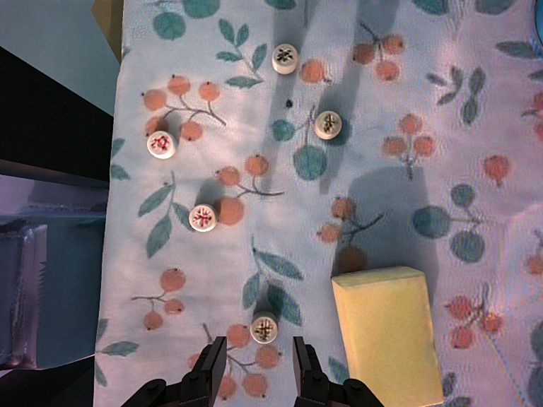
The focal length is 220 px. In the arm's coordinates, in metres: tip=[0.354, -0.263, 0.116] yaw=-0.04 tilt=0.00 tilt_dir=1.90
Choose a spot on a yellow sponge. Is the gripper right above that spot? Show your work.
Yellow sponge: pixel (371, 314)
Where the gripper would land: (261, 329)
Gap right in the picture ≈ 0.085 m
Gap up in the picture ≈ 0.021 m
Picture right, in the arm's axes = (cos(yaw), sin(yaw)) = (cos(-0.04), sin(-0.04)) = (0.999, -0.040)
Picture up, in the arm's axes = (-sin(yaw), cos(yaw)) = (0.040, 0.999)
Move = gap right × picture right + gap up × picture up = 0.085 × (0.999, -0.040) + 0.021 × (0.040, 0.999) = (0.086, 0.018) m
Goal = tip + move = (0.354, -0.263) + (0.086, 0.018) = (0.440, -0.245) m
Distance to move = √(0.086² + 0.018²) = 0.088 m
Lined up (within 0.02 m)? 0.088 ≥ 0.02, so no
